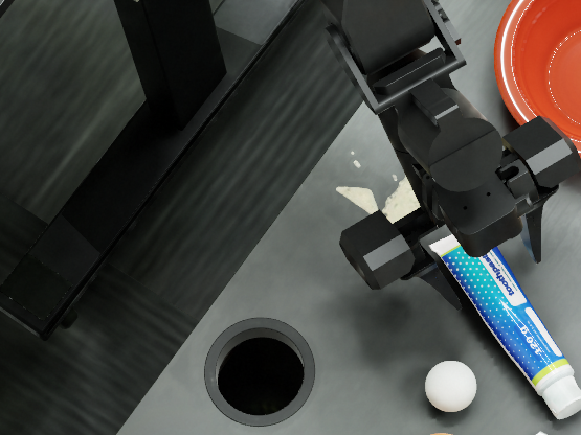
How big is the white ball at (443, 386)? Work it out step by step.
True size ≈ 4.0 cm
Opposite edges: (425, 386), (476, 386)
Size in the image = 476 - 425 = 51 px
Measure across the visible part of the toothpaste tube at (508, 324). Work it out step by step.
True size ≈ 3.7 cm
Opposite edges: (494, 335), (532, 307)
Size in the image = √((532 - 494)² + (335 - 307)²) = 47 px
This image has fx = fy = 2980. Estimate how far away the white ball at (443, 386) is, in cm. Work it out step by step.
Depth = focal length × true size / size in the image = 2980 × 4.0 / 51 = 233.7 cm
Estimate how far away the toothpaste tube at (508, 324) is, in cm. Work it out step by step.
Depth = focal length × true size / size in the image = 2980 × 3.7 / 47 = 234.6 cm
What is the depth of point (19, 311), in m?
3.055
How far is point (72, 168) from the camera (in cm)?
317.3
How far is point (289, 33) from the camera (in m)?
3.205
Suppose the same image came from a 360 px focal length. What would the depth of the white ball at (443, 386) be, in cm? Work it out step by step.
Depth = focal length × true size / size in the image = 360 × 4.0 / 51 = 28.2 cm
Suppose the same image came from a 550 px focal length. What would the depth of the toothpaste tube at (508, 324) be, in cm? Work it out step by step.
Depth = focal length × true size / size in the image = 550 × 3.7 / 47 = 43.3 cm
